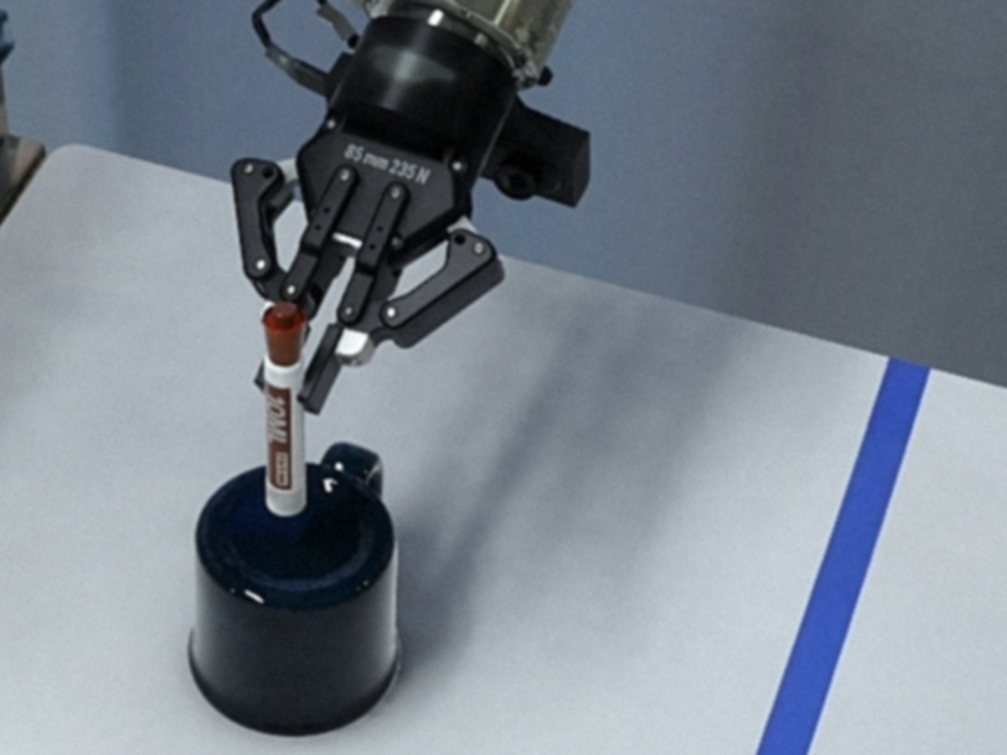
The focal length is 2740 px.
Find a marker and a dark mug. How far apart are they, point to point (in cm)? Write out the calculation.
Marker: at (285, 450), depth ≈ 121.9 cm
Dark mug: at (268, 628), depth ≈ 126.1 cm
Offset in the image plane ≈ 8.1 cm
Depth offset = 126.1 - 121.9 = 4.2 cm
Straight-line distance = sqrt(offset in the image plane^2 + depth offset^2) = sqrt(8.1^2 + 4.2^2) = 9.1 cm
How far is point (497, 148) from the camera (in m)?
1.298
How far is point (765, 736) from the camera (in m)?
1.334
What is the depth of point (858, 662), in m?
1.369
